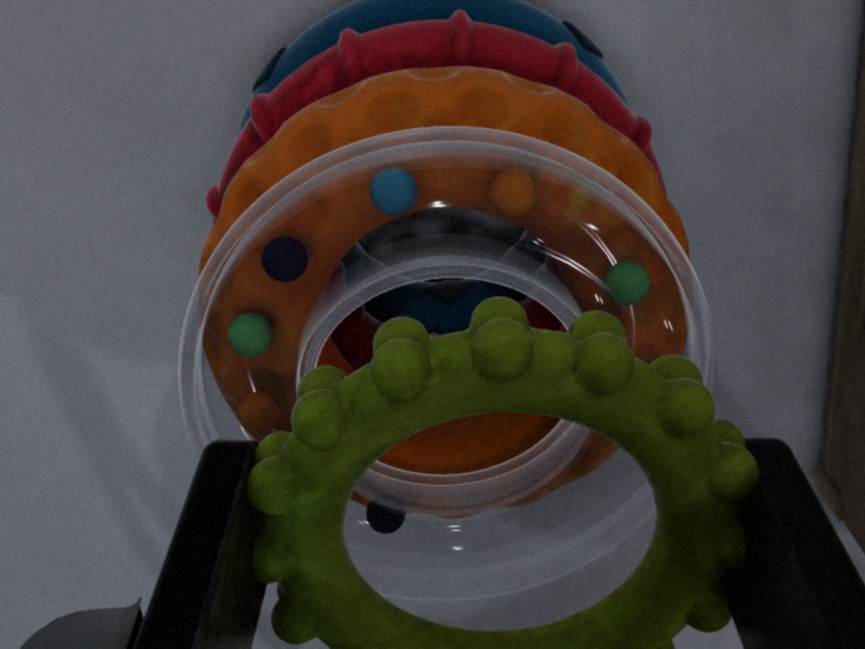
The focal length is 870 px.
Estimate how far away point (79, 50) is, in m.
0.199
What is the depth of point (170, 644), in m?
0.086
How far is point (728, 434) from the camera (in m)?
0.110
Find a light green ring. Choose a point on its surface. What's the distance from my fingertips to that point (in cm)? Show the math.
Where the fingertips would meet: pixel (492, 489), depth ≈ 12.6 cm
Light green ring: pixel (676, 465), depth ≈ 10.6 cm
Ahead = object depth − fingertip depth = 10.6 − 12.6 = -2.0 cm
Right of the fingertips ≈ 2.1 cm
Down from the fingertips ≈ -0.7 cm
Straight-line distance = √(ahead² + right² + down²) = √((-2.0)² + 2.1² + (-0.7)²) = 3.0 cm
